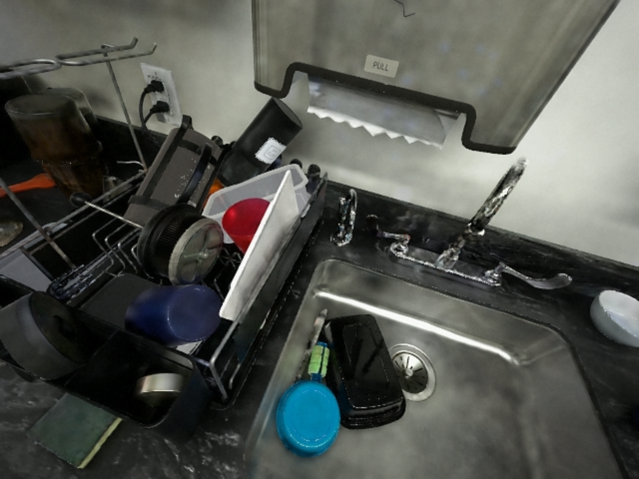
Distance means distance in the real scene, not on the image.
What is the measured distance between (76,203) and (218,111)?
1.120 ft

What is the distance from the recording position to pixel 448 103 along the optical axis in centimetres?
27.1

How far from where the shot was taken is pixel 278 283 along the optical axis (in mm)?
397

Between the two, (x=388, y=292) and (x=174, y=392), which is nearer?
(x=174, y=392)

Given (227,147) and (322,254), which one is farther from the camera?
(322,254)

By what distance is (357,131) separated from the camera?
52.6 cm

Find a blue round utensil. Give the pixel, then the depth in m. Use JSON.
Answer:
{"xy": [302, 425], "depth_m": 0.443}

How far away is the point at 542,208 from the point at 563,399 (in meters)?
0.367

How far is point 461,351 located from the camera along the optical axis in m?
0.625

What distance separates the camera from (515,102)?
26.3 centimetres

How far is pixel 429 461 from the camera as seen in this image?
1.550 ft

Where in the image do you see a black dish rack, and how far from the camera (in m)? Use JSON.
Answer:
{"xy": [220, 368], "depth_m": 0.388}

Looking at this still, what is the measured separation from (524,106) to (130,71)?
2.432 ft

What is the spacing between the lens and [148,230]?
301 mm

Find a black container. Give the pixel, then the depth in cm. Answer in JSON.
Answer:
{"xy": [372, 370], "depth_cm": 52.1}

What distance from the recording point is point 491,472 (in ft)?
1.548

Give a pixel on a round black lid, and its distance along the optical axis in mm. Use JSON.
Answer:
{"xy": [198, 246], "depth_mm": 326}

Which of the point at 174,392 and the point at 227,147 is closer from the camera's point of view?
the point at 174,392

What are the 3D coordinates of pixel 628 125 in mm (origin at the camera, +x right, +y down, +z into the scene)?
(474, -176, 403)

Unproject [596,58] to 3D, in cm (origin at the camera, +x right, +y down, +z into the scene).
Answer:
(38.7, -25.3, 36.6)

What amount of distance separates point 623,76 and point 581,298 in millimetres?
465
